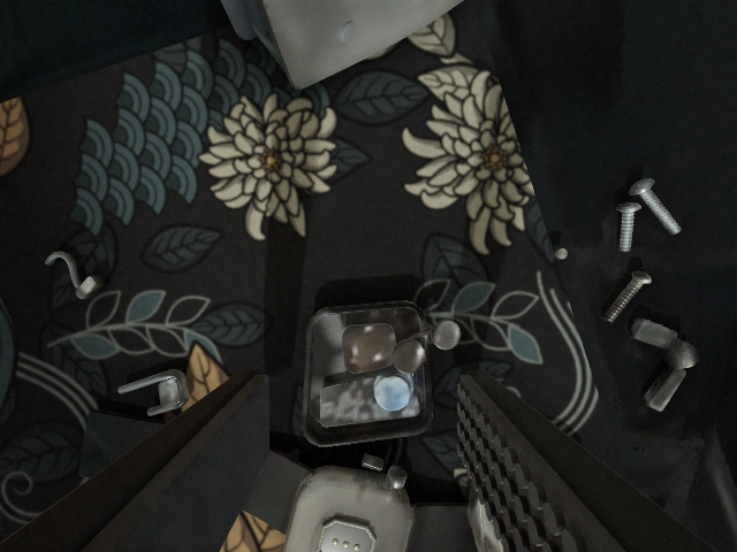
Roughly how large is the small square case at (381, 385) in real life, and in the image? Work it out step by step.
Actual span ≈ 3.7 cm
Endpoints: (381, 302), (381, 440)
Apparent span = 440 - 302 = 138 px
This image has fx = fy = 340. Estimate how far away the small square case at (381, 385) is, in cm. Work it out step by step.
Distance = focal length * actual span / apparent span = 340 * 3.7 / 138 = 9.1 cm
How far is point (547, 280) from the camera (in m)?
0.10
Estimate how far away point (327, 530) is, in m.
0.09
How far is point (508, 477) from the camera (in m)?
0.05
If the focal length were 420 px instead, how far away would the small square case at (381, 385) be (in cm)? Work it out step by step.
Distance = focal length * actual span / apparent span = 420 * 3.7 / 138 = 11.3 cm
